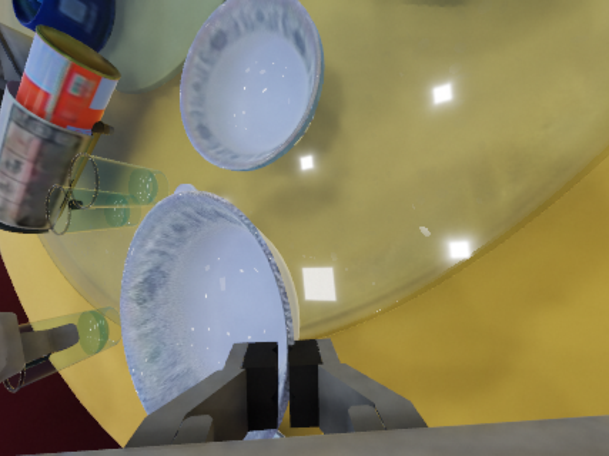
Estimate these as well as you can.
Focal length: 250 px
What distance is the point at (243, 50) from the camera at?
18.8 cm.
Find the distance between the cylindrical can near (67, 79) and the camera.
24.1 cm.
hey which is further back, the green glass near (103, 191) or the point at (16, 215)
The point at (16, 215).
